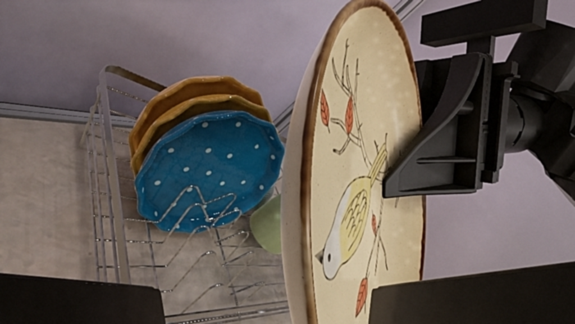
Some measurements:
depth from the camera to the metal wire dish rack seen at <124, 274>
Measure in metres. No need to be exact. 0.27
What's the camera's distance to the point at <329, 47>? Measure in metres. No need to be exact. 0.11
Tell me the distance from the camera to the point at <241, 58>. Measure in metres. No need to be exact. 0.66
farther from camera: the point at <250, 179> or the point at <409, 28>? point at <409, 28>
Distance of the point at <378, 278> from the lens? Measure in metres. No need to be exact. 0.22
